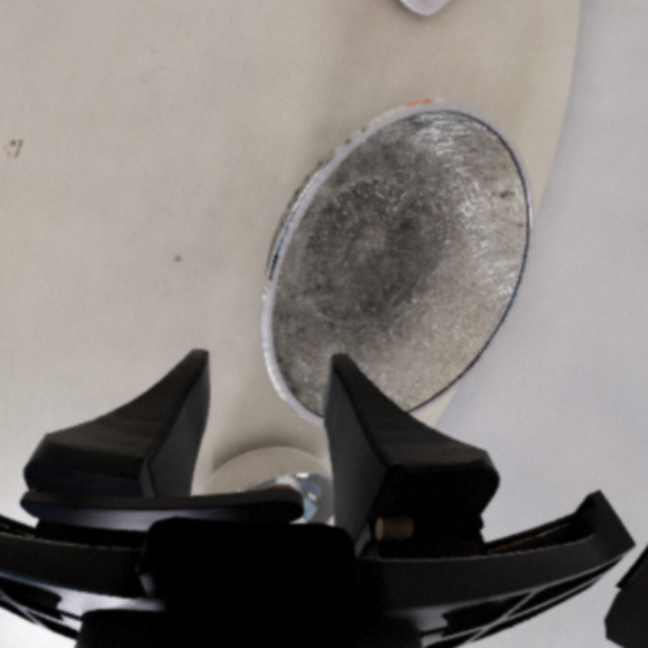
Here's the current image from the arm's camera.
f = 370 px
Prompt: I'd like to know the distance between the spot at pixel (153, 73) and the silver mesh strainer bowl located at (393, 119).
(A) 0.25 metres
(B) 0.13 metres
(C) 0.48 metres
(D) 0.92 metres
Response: B

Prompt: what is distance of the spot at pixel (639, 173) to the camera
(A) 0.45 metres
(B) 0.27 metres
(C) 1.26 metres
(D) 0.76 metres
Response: B

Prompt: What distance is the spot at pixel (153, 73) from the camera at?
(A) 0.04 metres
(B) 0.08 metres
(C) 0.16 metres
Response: C

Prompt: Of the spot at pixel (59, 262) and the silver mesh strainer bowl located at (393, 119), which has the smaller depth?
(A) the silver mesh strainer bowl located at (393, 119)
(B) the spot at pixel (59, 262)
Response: A

